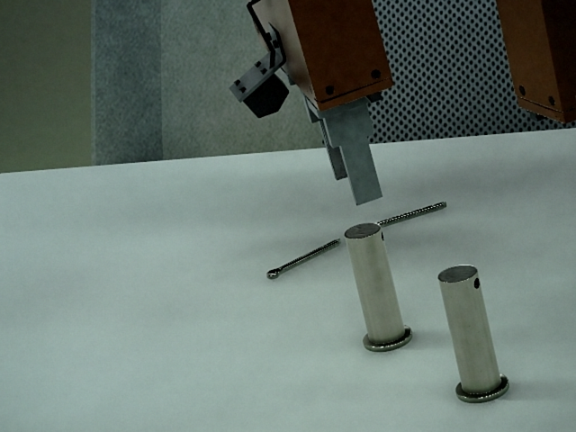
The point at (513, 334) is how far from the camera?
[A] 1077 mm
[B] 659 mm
A

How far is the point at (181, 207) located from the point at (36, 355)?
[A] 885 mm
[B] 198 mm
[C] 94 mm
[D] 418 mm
B

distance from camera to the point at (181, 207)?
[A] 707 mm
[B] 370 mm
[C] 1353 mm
C

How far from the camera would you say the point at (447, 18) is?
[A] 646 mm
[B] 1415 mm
B

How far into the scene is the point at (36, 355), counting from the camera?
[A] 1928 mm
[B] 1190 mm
B

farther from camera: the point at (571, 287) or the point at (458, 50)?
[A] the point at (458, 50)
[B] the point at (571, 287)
A

